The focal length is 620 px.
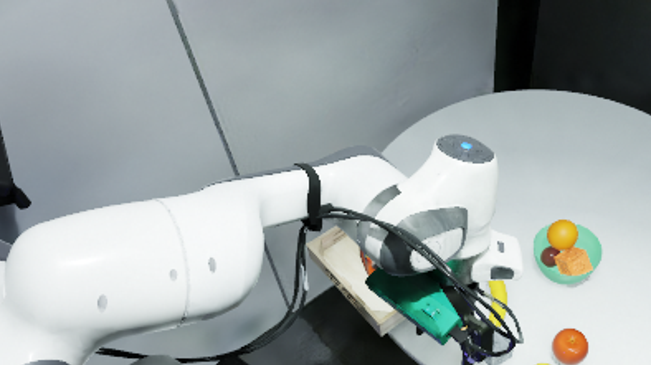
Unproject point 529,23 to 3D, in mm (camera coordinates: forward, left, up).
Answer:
(2136, -714, 556)

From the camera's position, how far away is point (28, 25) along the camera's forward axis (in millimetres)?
1256

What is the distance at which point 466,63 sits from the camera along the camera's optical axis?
2048mm

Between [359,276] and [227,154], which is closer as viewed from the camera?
[359,276]

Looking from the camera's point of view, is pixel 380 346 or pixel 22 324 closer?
pixel 22 324

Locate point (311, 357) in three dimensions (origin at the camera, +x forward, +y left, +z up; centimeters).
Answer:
(214.0, 4.4, -60.3)

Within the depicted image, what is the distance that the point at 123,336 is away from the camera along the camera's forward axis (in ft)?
1.70

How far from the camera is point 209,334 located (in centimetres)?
205.0

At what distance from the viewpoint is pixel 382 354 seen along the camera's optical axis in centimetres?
209.9

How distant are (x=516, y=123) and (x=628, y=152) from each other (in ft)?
1.05

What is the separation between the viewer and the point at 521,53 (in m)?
2.21

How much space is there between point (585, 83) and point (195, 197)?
5.979ft

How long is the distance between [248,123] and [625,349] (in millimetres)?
1061

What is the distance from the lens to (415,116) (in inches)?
80.53

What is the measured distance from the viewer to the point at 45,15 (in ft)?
4.14

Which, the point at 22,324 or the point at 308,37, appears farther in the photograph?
the point at 308,37

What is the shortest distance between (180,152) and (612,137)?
1.13 meters
